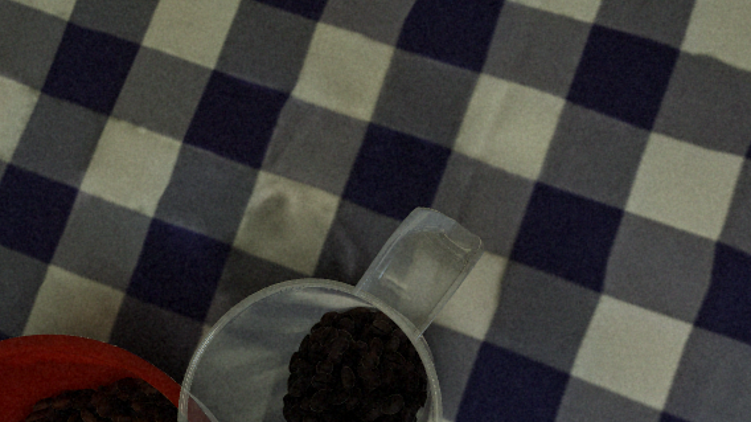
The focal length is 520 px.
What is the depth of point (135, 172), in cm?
26.2
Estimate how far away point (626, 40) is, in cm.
24.9
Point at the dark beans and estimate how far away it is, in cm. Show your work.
Position in the image: (352, 386)
Opposite edges: (346, 351), (366, 403)
Span in pixels = √((366 - 346)² + (403 - 351)²) = 56 px
Real span ≈ 2.4 cm
Distance from the camera = focal length × real span / span in pixels = 520 × 2.4 / 56 = 22.3 cm
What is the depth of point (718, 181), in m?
0.240
